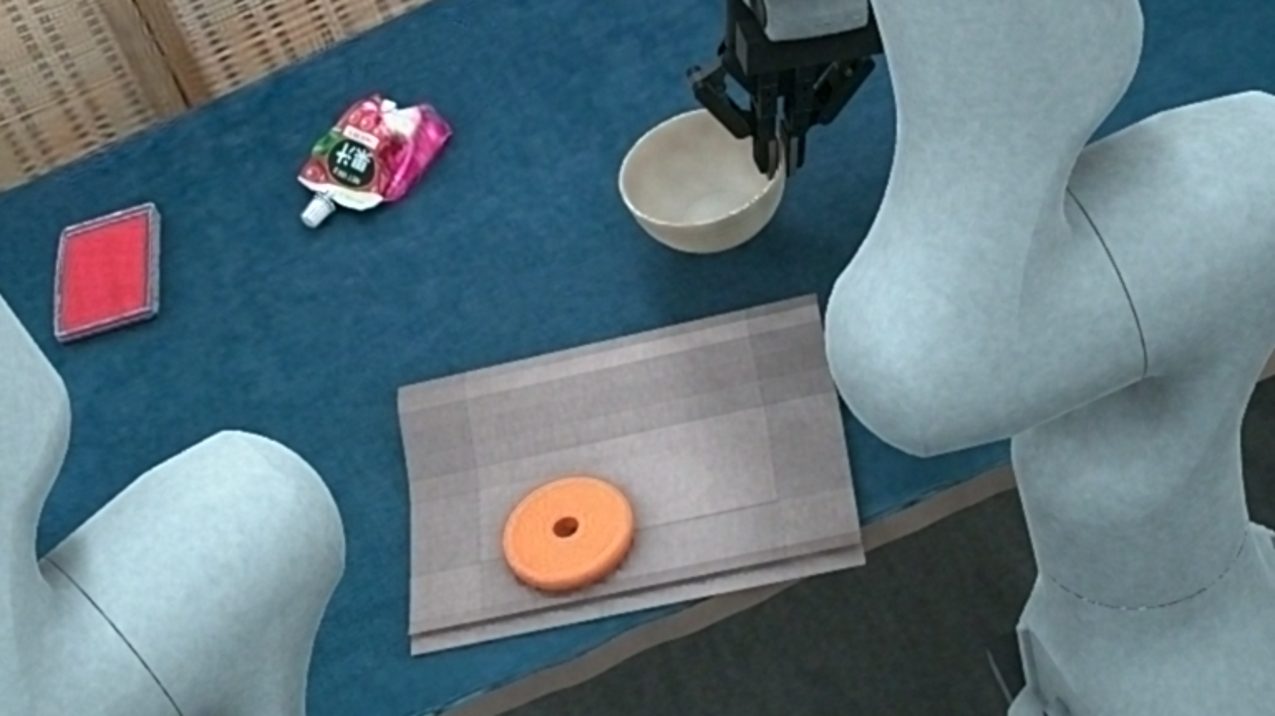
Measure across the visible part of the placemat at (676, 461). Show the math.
Physical span ≈ 29.6 cm
Edge pixels: (411, 515), (843, 428)
Span in the image = √((843 - 411)² + (515 - 428)²) = 441 px
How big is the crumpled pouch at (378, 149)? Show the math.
Physical span ≈ 11.1 cm
Edge pixels: (326, 205), (423, 102)
Span in the image = √((423 - 326)² + (205 - 102)²) = 141 px
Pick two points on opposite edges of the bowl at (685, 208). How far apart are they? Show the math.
Physical span ≈ 11.7 cm
Edge pixels: (625, 158), (777, 205)
Span in the image = √((777 - 625)² + (205 - 158)²) = 159 px
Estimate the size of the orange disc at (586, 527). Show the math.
Physical span ≈ 8.6 cm
Edge pixels: (505, 554), (631, 513)
Span in the image = √((631 - 505)² + (554 - 513)²) = 133 px
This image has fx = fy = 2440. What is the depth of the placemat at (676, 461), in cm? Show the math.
Distance from the camera = focal length × physical span / span in the image = 2440 × 29.6 / 441 = 163.8 cm
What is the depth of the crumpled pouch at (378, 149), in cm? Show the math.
Distance from the camera = focal length × physical span / span in the image = 2440 × 11.1 / 141 = 192.1 cm
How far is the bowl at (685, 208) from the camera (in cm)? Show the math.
Distance from the camera = focal length × physical span / span in the image = 2440 × 11.7 / 159 = 179.5 cm
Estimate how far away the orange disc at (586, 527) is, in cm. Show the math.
Distance from the camera = focal length × physical span / span in the image = 2440 × 8.6 / 133 = 157.8 cm
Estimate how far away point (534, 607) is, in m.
1.566
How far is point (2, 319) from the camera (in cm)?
111.3
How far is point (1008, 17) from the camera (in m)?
1.030
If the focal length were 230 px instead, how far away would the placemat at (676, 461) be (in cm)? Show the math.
Distance from the camera = focal length × physical span / span in the image = 230 × 29.6 / 441 = 15.4 cm
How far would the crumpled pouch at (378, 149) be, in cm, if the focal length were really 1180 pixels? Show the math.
Distance from the camera = focal length × physical span / span in the image = 1180 × 11.1 / 141 = 92.9 cm
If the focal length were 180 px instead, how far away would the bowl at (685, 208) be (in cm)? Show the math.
Distance from the camera = focal length × physical span / span in the image = 180 × 11.7 / 159 = 13.2 cm
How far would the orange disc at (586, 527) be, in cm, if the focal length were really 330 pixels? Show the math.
Distance from the camera = focal length × physical span / span in the image = 330 × 8.6 / 133 = 21.3 cm
